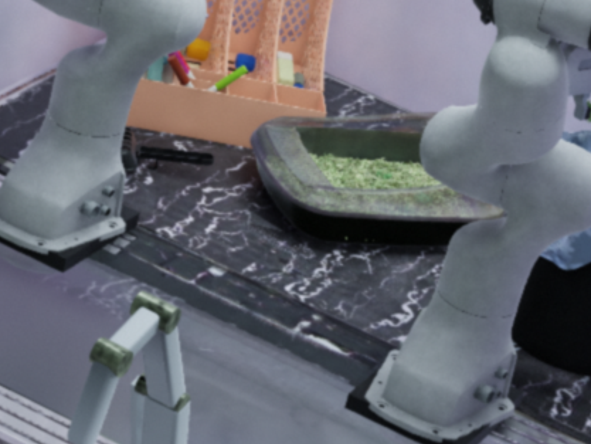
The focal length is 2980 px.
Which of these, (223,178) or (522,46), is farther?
(223,178)

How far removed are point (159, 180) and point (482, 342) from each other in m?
0.680

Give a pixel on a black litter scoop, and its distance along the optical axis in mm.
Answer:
(139,153), 4360 mm

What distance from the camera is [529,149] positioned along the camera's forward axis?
368.5 cm

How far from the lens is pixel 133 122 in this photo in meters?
4.492

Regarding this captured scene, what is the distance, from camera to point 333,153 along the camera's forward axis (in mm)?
4520

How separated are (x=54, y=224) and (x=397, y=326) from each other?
19.58 inches

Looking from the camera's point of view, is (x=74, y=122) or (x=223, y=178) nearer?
(x=74, y=122)

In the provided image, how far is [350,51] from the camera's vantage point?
483.0 centimetres

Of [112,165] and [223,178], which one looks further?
[223,178]

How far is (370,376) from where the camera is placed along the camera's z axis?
155.59 inches

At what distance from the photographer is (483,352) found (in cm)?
389.2

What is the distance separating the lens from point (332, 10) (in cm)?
482.1

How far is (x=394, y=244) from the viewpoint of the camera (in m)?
4.335

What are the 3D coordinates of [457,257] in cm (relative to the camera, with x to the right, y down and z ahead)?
(21.0, 4.6, 387.0)

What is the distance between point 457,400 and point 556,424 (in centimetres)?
20.3

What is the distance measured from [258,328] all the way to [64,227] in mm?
301

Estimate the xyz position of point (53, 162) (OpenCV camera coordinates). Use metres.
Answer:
(-0.332, -0.081, 4.077)
